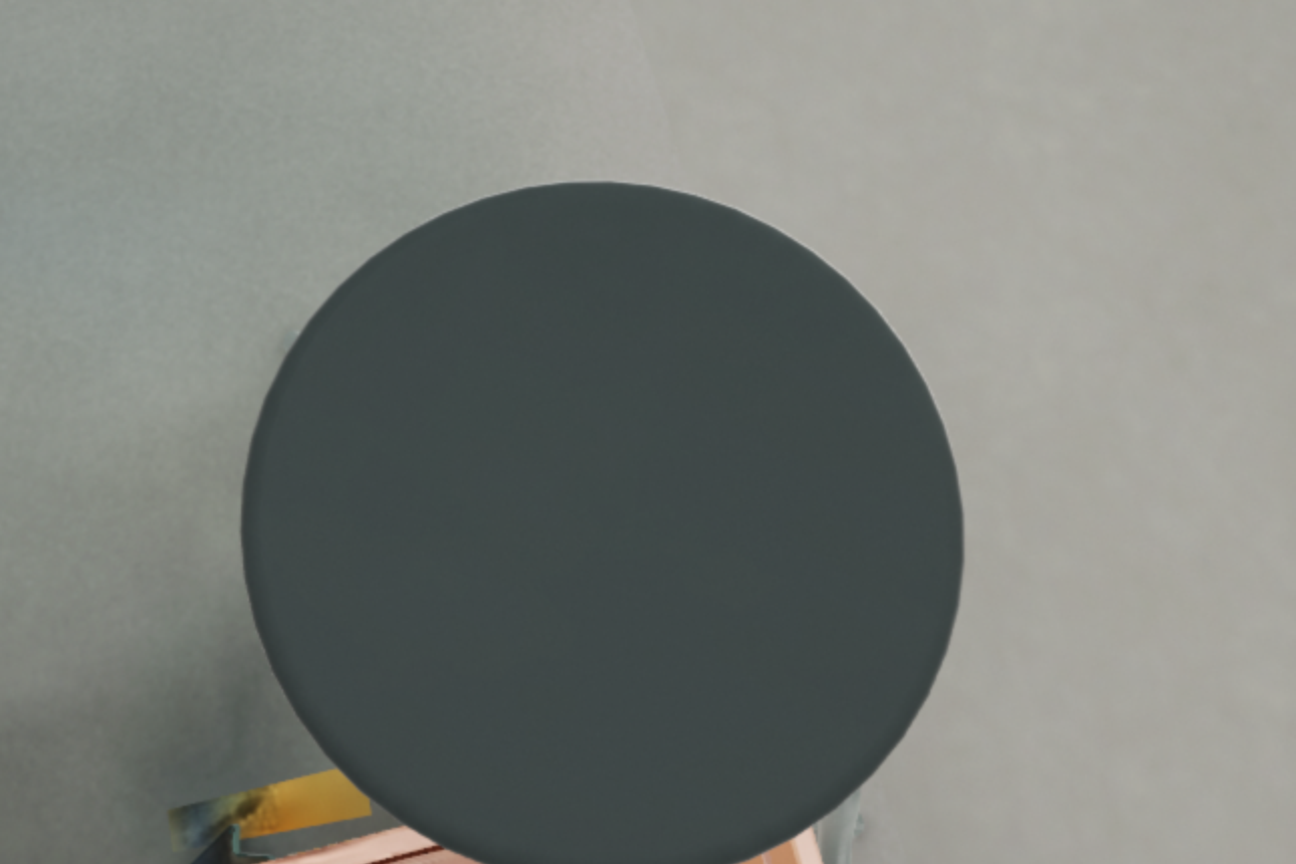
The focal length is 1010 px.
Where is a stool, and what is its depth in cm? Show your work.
Pixel: (682, 650)
Opposite edges: (257, 422), (948, 646)
Apparent span = sqrt((948 - 257)^2 + (646 - 422)^2) = 726 px
Actual span: about 29.1 cm
Depth = focal length * actual span / apparent span = 1010 * 29.1 / 726 = 40.5 cm
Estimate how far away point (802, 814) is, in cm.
38.1
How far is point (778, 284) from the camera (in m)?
0.438
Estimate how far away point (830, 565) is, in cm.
40.6
